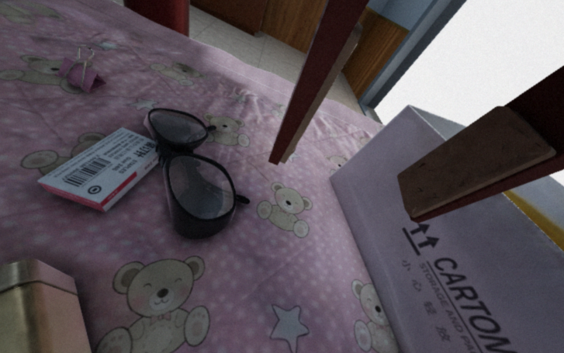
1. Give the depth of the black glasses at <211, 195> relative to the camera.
15.2 centimeters
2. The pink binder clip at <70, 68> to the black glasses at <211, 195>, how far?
20.0 centimeters
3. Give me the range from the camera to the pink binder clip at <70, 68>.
18.8 centimeters
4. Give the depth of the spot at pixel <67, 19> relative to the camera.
25.0 centimeters
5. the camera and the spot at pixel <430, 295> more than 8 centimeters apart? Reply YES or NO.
YES
